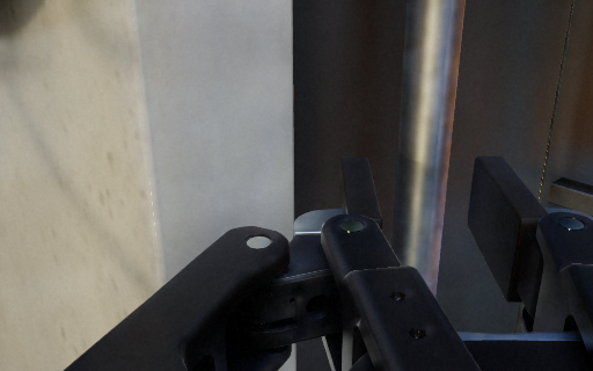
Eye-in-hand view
In this photo, of the spot at (485,43) and the spot at (87,93), the more distant one is the spot at (485,43).
In camera coordinates, the spot at (401,8) has a depth of 19 centimetres.
The spot at (315,234) lies at roughly 13 centimetres from the camera.
The actual distance between the spot at (87,93) and the spot at (401,8) is close to 10 centimetres.
From where the picture was taken, the spot at (463,346) is about 8 centimetres away.
Measured from the camera, the spot at (509,269) is 14 centimetres away.
The spot at (521,268) is at a depth of 13 centimetres.
